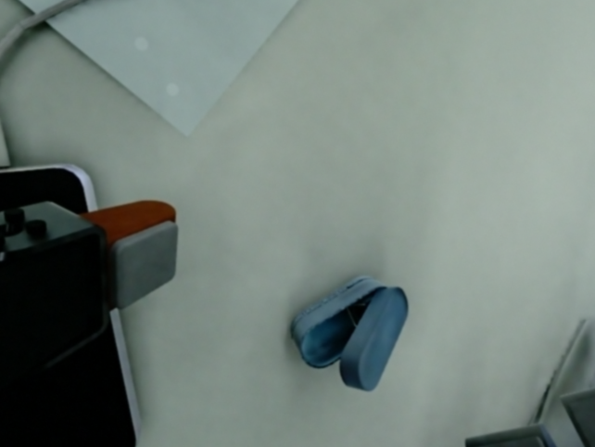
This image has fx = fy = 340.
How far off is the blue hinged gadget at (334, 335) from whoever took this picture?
Roughly 208 millimetres.
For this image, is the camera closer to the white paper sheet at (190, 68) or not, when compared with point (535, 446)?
No.
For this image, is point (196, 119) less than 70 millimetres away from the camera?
No.
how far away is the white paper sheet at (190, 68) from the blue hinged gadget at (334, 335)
Roughly 170 millimetres.
